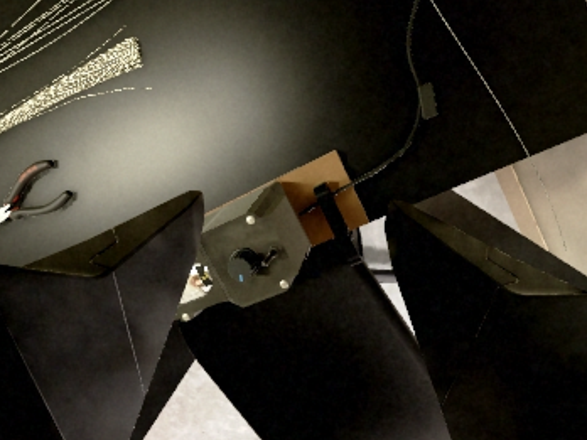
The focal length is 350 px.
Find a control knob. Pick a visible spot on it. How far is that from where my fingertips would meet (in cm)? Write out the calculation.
Where the fingertips would meet: at (295, 211), depth: about 11.2 cm
Control knob: at (245, 267), depth: about 23.7 cm
Ahead = object depth - fingertip depth = 23.7 - 11.2 = 12.5 cm
Right of the fingertips: about -3.0 cm
Down from the fingertips: about 3.6 cm
Straight-line distance = sqrt(ahead^2 + right^2 + down^2) = sqrt(12.5^2 + (-3.0)^2 + 3.6^2) = 13.3 cm
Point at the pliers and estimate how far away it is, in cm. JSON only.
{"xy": [24, 177], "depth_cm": 38.0}
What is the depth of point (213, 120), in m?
0.339
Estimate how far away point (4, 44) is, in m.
0.357
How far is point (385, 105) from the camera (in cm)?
30.9
